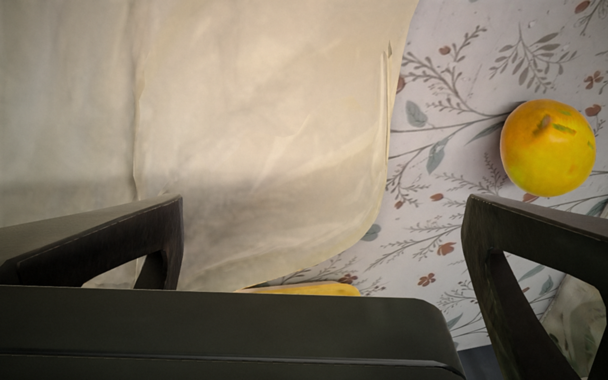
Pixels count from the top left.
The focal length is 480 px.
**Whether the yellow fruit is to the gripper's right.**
yes

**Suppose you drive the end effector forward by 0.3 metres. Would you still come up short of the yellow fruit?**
no

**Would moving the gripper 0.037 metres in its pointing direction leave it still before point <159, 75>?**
yes

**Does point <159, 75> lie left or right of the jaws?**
left

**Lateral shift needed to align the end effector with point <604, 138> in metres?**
0.200 metres right

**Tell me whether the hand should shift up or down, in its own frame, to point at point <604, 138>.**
down

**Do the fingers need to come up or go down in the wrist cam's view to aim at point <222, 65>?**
up

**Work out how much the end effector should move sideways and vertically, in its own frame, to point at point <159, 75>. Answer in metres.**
0.059 metres left, then 0.023 metres up

